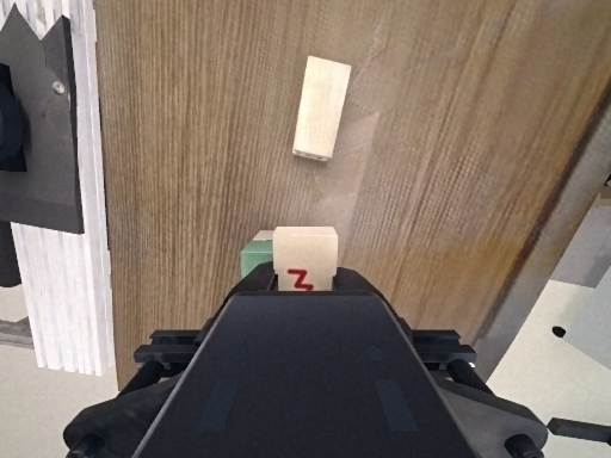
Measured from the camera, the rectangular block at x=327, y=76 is 14 centimetres away.
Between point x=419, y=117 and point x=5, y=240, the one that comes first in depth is point x=419, y=117.
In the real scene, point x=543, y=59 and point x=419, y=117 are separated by 10 centimetres, point to point.
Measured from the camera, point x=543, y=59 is 16 centimetres away.
